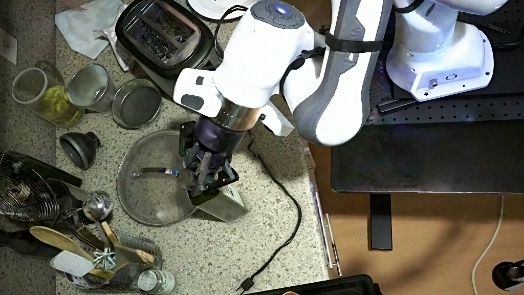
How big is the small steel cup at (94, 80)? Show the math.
True size ≈ 11.2 cm
Endpoints: (85, 108), (100, 64)
Apparent size = √((100 - 85)² + (108 - 64)²) = 46 px
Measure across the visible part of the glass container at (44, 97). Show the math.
True size ≈ 17.0 cm
Endpoints: (25, 69), (66, 127)
Apparent size = √((66 - 25)² + (127 - 69)²) = 71 px
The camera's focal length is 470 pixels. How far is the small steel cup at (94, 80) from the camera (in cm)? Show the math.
Distance from the camera = focal length · true size / apparent size = 470 · 11.2 / 46 = 114.4 cm
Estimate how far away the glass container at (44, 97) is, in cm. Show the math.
Distance from the camera = focal length · true size / apparent size = 470 · 17.0 / 71 = 112.5 cm
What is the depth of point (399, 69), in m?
1.014
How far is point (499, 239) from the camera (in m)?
1.690
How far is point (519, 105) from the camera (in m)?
1.011
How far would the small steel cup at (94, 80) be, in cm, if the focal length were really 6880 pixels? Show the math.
Distance from the camera = focal length · true size / apparent size = 6880 · 11.2 / 46 = 1675.1 cm
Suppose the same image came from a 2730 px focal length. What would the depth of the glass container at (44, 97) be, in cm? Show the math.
Distance from the camera = focal length · true size / apparent size = 2730 · 17.0 / 71 = 653.7 cm
